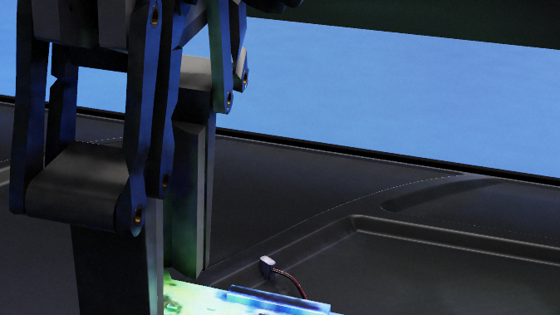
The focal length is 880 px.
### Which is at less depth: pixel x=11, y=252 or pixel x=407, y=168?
It's pixel x=11, y=252.

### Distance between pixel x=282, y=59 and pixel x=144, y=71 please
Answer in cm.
That's roughly 53.9 centimeters.

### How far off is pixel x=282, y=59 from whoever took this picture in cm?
Looks like 73.9 centimeters.

